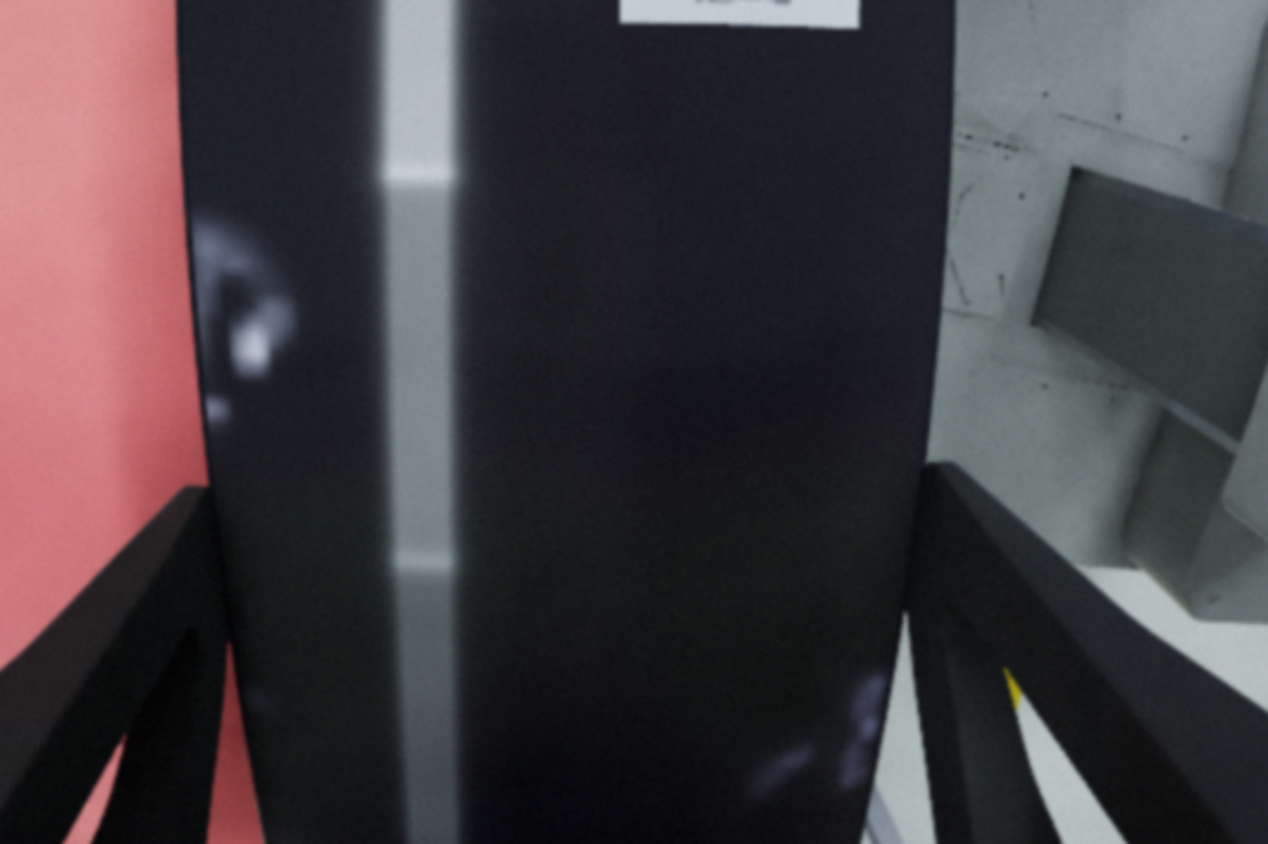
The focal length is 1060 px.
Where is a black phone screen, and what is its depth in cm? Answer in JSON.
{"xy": [542, 382], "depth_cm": 10.4}
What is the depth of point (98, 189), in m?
0.118
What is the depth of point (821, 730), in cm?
11.3
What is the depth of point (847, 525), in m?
0.107
